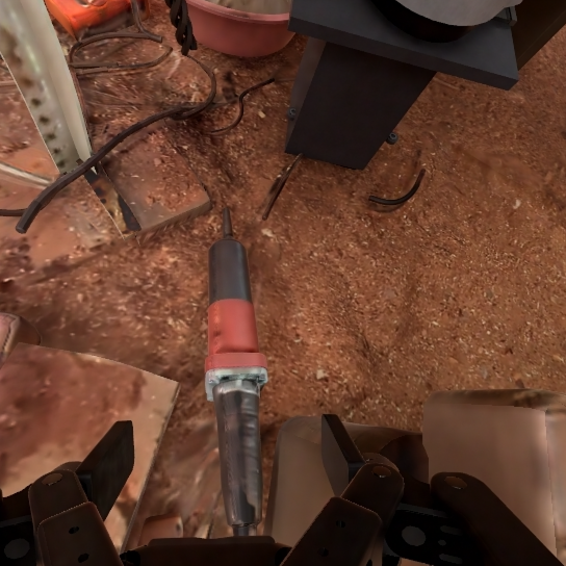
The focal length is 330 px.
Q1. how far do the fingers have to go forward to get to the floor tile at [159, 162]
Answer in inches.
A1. 13.0

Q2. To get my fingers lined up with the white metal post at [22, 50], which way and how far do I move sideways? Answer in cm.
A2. 17.8 left

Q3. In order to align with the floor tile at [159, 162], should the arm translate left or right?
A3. left

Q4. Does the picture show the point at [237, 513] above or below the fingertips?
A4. below

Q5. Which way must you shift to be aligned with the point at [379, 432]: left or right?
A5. right

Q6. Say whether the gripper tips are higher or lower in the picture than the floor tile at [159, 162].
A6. lower

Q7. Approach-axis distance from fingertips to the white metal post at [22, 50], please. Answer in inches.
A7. 5.9

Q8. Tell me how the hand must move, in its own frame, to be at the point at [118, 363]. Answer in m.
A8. 0.109 left, 0.016 down and 0.150 forward

